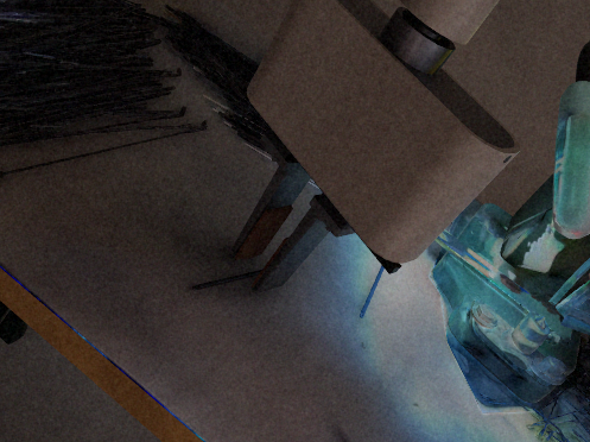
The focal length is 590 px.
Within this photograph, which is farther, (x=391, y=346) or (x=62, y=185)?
(x=391, y=346)

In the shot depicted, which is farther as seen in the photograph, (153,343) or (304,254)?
(304,254)

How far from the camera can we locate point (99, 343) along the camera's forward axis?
312 millimetres

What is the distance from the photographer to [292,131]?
13.13 inches

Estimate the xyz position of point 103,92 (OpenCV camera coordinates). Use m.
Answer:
(-0.147, -0.099, 0.459)

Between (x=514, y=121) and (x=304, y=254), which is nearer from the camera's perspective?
(x=304, y=254)

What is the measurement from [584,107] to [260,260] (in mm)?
240

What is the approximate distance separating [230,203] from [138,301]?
130mm

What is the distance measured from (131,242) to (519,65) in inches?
43.67

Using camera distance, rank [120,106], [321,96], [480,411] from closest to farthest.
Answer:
[321,96]
[480,411]
[120,106]

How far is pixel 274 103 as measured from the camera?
0.340m

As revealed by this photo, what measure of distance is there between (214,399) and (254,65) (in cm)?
41.4

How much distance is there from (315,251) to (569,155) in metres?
0.198

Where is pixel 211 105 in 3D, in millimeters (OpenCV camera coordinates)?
(-76, -107, 544)

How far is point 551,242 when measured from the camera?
20.47 inches

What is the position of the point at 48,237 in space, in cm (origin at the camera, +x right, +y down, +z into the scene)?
(-14.0, 0.9, 34.5)

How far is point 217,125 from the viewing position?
20.61 inches

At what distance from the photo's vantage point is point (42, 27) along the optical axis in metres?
0.456

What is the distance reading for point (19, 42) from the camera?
1.443ft

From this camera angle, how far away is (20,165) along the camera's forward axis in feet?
1.224

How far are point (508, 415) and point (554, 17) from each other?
39.70 inches

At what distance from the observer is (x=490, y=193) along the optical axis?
1.374m

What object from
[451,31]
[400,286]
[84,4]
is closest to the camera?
[451,31]
